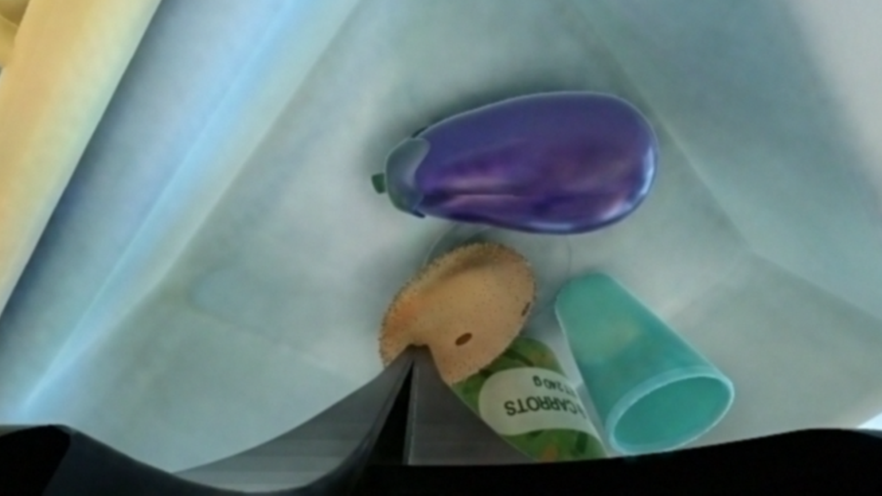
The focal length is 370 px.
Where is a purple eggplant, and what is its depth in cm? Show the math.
Location: (570, 172)
Opposite edges: (384, 163), (658, 163)
Size in pixels = 658 − 384 = 274 px
Physical size ≈ 6.8 cm
Depth = focal length × physical size / size in pixels = 370 × 6.8 / 274 = 9.2 cm
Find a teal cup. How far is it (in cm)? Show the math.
Location: (672, 409)
Opposite edges: (594, 405), (668, 324)
Size in pixels = √((668 − 594)² + (405 − 324)²) = 110 px
Physical size ≈ 3.7 cm
Depth = focal length × physical size / size in pixels = 370 × 3.7 / 110 = 12.4 cm
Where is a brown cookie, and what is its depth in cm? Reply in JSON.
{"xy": [472, 304], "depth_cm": 11.2}
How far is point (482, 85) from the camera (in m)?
0.111
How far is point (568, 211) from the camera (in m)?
0.090
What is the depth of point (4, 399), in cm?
6.7
